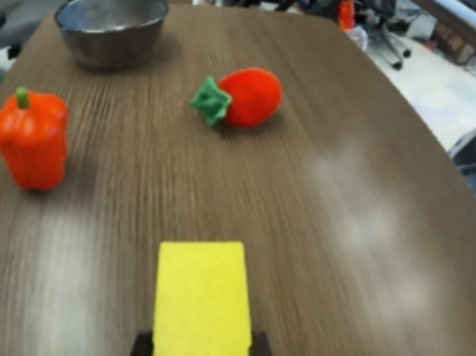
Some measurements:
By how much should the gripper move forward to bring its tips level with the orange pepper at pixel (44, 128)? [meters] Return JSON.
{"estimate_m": 0.073}
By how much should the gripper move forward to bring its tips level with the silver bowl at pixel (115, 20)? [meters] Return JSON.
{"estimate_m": 0.281}
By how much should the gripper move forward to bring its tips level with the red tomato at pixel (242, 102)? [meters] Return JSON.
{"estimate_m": 0.145}
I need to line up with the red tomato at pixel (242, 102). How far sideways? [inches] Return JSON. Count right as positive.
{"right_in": 1.0}
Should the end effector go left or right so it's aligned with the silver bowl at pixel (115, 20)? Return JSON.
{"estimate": "left"}
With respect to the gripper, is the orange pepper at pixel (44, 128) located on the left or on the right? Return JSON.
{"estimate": "left"}
